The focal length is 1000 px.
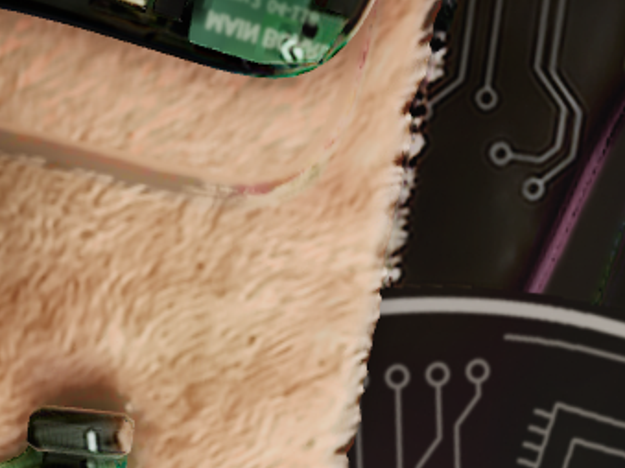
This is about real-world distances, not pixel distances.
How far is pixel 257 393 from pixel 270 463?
0.038ft

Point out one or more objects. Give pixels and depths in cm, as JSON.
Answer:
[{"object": "small green circuit board", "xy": [61, 439], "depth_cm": 14.5}]

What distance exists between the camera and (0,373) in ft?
0.501

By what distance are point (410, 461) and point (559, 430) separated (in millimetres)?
27

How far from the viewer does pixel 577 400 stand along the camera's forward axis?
0.559 feet

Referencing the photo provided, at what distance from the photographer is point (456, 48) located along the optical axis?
16.5 cm

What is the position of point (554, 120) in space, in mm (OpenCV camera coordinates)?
(40, -19, 167)

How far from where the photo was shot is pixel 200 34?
0.484ft

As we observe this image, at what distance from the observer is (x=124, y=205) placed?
0.155 m

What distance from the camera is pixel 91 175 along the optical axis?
154 millimetres

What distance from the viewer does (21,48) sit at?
15.3cm

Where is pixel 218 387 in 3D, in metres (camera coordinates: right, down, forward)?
(-0.015, 0.024, 0.158)

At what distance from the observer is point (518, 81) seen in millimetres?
166

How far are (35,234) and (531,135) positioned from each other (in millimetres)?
81

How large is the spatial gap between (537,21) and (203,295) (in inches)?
2.79
